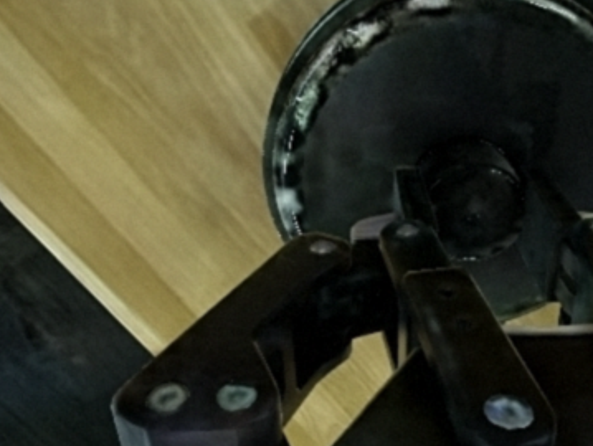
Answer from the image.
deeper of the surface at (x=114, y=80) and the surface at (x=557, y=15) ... the surface at (x=114, y=80)
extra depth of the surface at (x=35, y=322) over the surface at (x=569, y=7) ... 1128 mm
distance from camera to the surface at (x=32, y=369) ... 1345 mm
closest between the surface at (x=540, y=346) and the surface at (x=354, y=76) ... the surface at (x=540, y=346)
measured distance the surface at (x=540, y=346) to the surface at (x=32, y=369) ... 1430 mm
